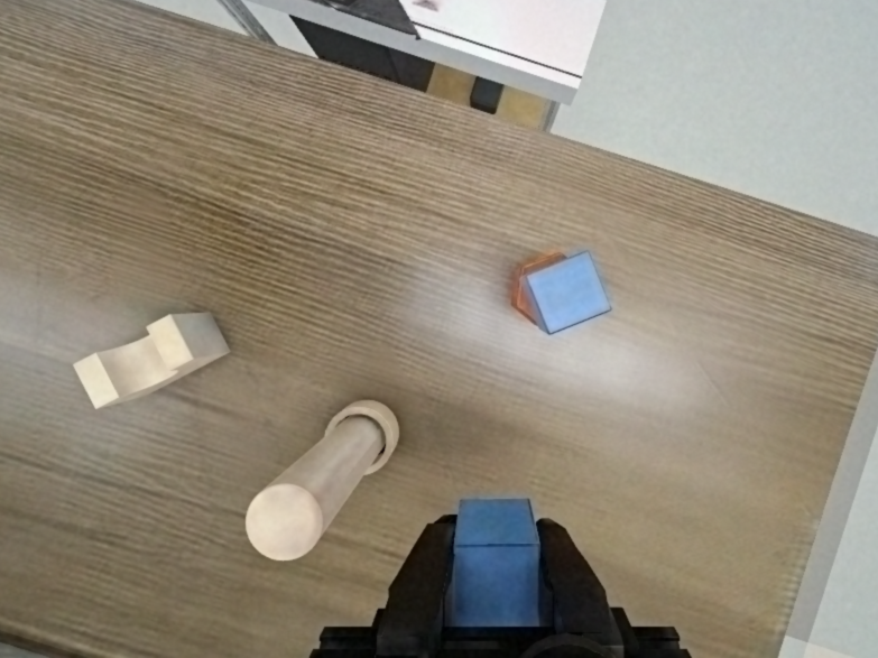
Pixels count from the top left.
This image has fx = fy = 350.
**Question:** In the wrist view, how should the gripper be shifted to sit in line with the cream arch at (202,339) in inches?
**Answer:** left by 6.7, up by 2.9

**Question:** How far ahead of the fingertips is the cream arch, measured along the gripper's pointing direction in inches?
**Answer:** 2.7

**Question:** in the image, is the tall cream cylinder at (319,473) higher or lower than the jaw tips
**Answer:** higher

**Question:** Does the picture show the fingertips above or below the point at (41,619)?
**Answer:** above

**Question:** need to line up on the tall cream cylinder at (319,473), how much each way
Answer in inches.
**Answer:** left by 2.9, up by 1.0

